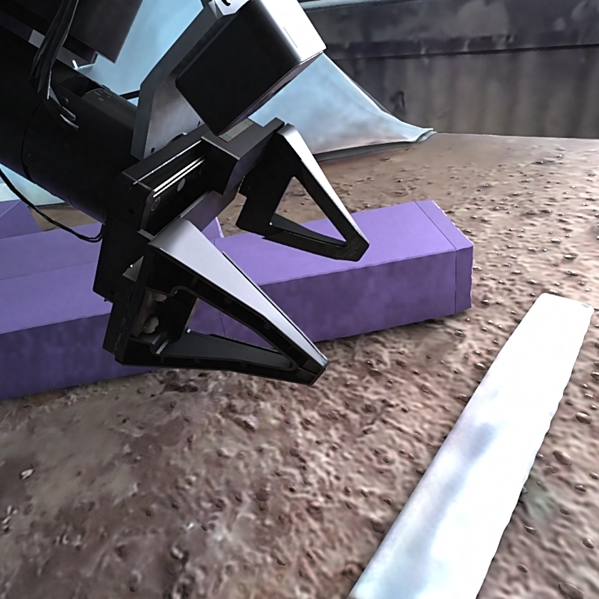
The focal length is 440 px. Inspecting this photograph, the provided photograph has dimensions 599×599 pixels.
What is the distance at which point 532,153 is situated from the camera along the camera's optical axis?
67.3 cm

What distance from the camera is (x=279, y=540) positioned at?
252 millimetres

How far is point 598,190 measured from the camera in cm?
54.6

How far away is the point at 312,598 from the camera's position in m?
0.23

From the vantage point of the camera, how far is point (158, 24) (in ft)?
2.11

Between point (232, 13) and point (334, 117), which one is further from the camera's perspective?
point (334, 117)

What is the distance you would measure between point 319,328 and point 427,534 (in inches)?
7.03

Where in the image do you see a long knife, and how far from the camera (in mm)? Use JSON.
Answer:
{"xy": [404, 595], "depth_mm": 214}

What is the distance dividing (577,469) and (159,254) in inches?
10.56

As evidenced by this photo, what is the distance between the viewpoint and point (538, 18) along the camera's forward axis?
97.6 centimetres

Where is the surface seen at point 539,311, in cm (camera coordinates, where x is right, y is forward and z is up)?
(19.9, 37.4, -1.0)

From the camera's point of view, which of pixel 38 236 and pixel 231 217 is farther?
pixel 231 217

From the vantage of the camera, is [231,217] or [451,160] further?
[451,160]

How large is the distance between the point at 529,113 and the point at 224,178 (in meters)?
1.18

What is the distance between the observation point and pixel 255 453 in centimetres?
30.1

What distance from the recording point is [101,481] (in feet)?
0.97

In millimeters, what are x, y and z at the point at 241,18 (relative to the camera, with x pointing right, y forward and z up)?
(-17, 129, 84)

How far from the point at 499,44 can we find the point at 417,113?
27.4 centimetres
